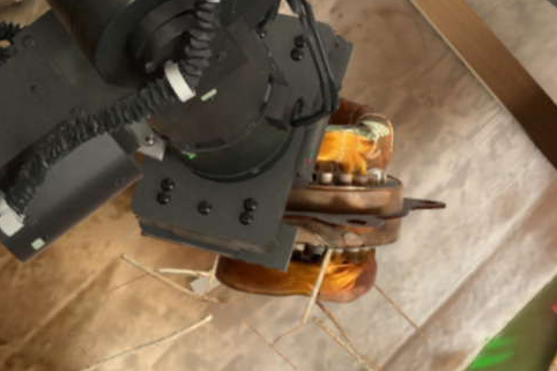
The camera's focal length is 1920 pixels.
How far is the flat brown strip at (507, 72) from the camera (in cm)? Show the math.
Actual span ≈ 2.3 cm
Endpoints: (487, 90), (519, 62)
Apparent span = √((519 - 487)² + (90 - 62)²) = 43 px
Distance from the camera = focal length · actual span / apparent span = 1920 · 2.3 / 43 = 102.7 cm
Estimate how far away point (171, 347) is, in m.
1.05
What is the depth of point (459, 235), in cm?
101.8
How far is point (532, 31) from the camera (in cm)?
104.3
